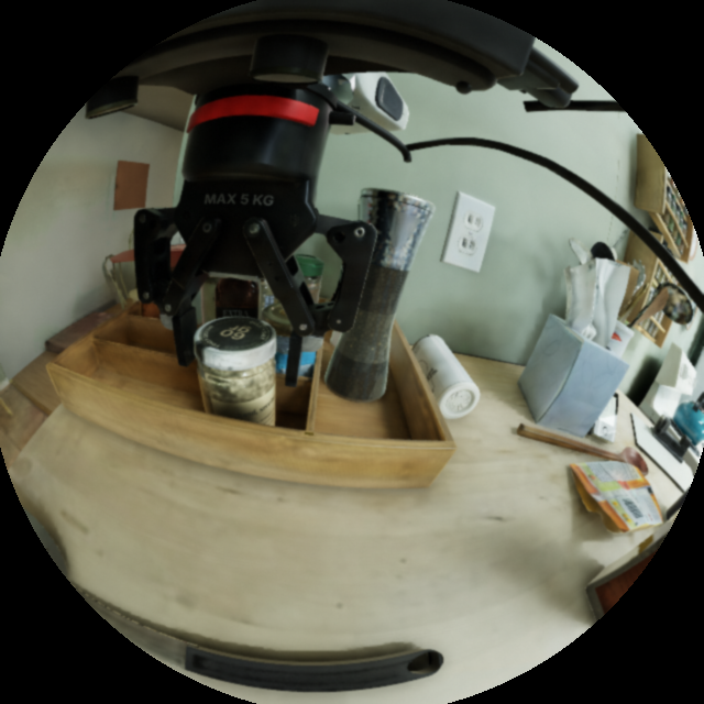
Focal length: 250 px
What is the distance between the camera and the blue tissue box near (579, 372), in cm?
22.1
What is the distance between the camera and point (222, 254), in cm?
11.2
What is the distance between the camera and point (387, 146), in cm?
26.1
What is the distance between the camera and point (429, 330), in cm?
40.1
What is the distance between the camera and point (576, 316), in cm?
23.6
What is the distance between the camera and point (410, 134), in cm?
25.0
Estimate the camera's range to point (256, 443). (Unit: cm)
13.8
